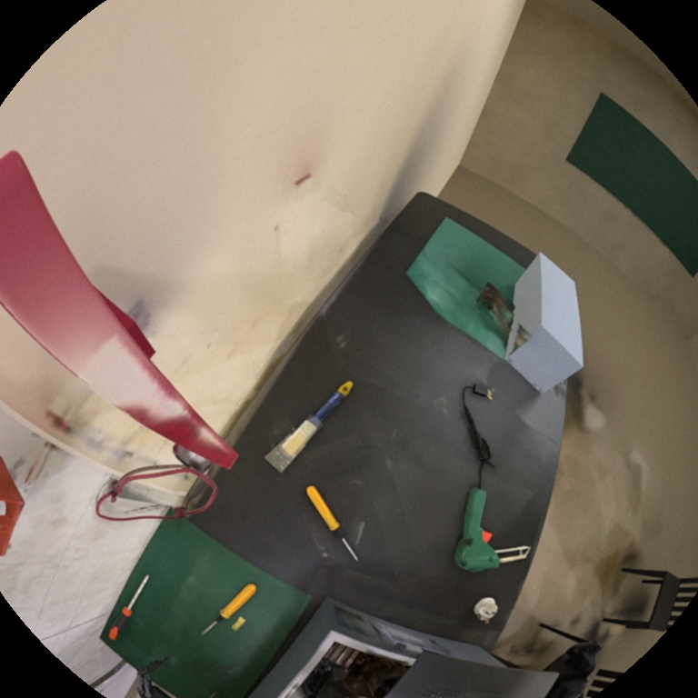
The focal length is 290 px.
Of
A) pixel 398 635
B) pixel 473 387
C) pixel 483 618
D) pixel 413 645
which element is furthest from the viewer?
pixel 473 387

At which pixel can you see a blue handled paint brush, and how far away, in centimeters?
(298,443), 55.0 centimeters

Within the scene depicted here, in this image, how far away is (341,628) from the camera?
289mm

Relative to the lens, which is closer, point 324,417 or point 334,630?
point 334,630

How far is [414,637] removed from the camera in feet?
1.11

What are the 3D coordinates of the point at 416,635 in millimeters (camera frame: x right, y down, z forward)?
(127, 537, 350)

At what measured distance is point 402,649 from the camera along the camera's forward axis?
266 millimetres

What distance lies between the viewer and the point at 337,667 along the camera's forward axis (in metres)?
0.25

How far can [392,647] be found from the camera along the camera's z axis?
0.27 meters

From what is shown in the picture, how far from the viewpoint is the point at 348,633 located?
27.8cm

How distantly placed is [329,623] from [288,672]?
0.420 ft

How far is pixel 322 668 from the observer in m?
0.26

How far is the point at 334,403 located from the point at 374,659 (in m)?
0.56

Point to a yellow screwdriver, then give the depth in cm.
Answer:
(334,523), 47.7 cm

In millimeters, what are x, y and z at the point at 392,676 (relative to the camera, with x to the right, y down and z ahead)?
(77, 584, 280)

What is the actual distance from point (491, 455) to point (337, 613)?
1.532 ft

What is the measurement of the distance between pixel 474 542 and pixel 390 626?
23.8cm

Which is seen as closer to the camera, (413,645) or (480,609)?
(413,645)

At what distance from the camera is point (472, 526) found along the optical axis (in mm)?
487
